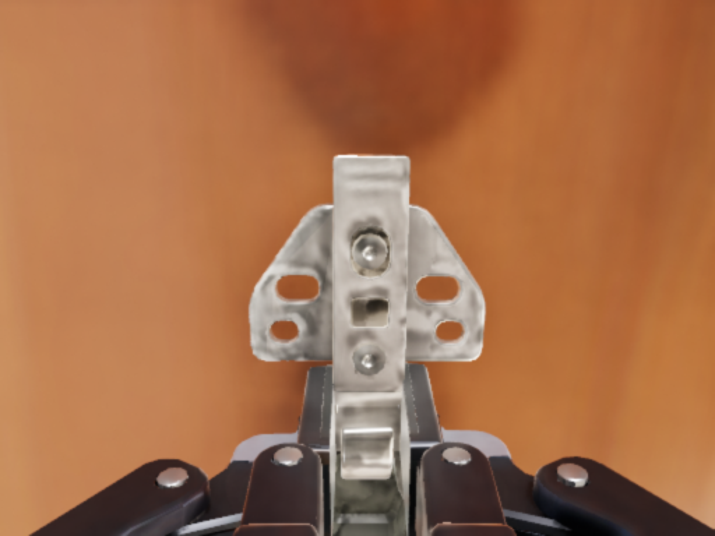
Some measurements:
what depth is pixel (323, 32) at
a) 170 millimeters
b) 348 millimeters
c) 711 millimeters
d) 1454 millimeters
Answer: a) 170 millimeters
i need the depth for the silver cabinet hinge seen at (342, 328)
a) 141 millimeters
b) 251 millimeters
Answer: a) 141 millimeters
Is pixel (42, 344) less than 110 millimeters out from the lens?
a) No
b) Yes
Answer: a) No
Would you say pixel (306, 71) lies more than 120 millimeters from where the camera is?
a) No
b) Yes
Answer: b) Yes
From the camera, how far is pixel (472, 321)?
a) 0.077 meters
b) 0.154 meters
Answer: b) 0.154 meters
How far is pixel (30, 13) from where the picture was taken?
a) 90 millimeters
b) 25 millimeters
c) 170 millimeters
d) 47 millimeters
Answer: c) 170 millimeters
